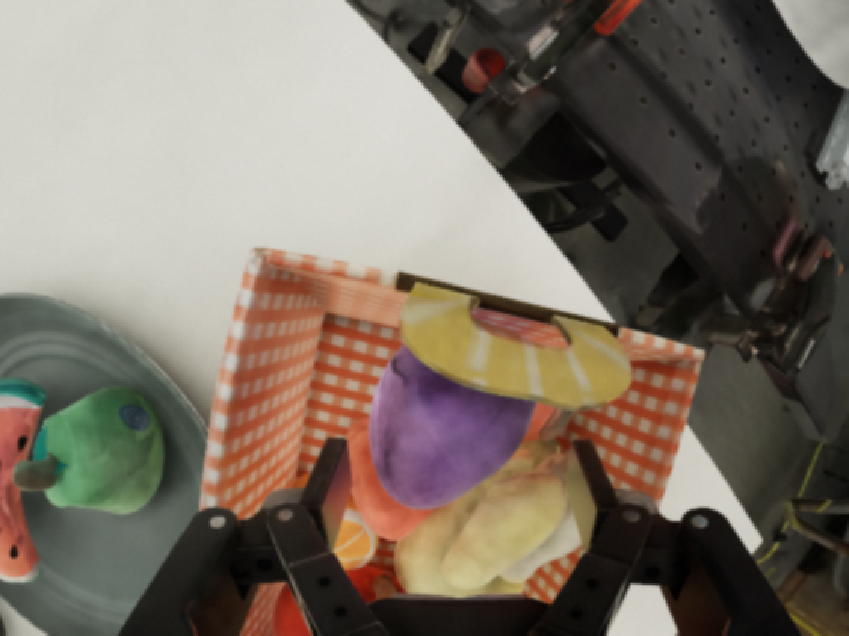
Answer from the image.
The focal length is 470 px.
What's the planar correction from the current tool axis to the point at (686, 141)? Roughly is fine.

Right by 0.13 metres, up by 0.12 metres

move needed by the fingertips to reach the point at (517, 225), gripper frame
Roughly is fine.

Right by 0.03 metres, up by 0.06 metres, forward by 0.12 metres

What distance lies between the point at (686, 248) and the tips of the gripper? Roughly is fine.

0.20 metres

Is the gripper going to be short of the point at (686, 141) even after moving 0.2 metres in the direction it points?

No

